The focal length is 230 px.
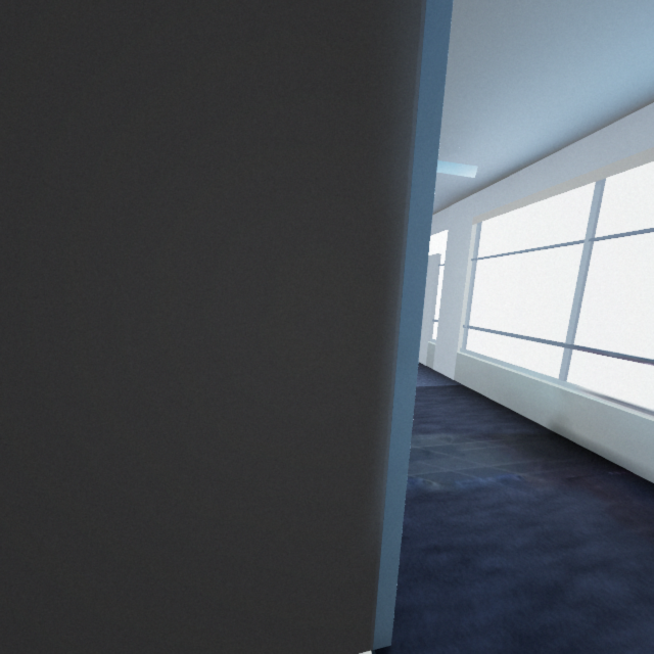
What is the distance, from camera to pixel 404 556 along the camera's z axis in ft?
3.747

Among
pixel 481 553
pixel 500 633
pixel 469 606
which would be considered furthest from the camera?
pixel 481 553

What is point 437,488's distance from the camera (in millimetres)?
1552

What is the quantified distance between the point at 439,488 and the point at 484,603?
58.8 cm

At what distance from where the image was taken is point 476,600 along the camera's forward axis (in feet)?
3.236

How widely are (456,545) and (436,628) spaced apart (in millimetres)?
394

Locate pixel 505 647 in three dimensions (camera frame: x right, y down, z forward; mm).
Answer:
(653, 1173, 856)

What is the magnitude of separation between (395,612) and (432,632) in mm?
135

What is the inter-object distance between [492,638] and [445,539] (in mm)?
358

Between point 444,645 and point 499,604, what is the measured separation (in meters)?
0.315

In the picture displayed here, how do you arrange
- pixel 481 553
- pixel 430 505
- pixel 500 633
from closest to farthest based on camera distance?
1. pixel 500 633
2. pixel 481 553
3. pixel 430 505

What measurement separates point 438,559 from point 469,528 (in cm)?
29.1

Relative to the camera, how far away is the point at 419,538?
123.2 cm

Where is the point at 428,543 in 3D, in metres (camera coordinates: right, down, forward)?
(0.526, 1.117, 1.208)

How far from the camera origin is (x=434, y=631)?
35.07 inches

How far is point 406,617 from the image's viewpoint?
92.5 cm

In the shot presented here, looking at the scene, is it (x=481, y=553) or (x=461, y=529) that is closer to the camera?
(x=481, y=553)

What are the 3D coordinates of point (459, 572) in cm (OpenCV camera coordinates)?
(61.3, 113.9, 108.3)

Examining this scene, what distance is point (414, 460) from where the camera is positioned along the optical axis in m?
1.815

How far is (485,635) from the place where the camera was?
885 millimetres

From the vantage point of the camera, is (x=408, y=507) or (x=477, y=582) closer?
(x=477, y=582)

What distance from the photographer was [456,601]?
0.980m

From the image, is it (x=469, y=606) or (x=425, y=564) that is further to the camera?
(x=425, y=564)
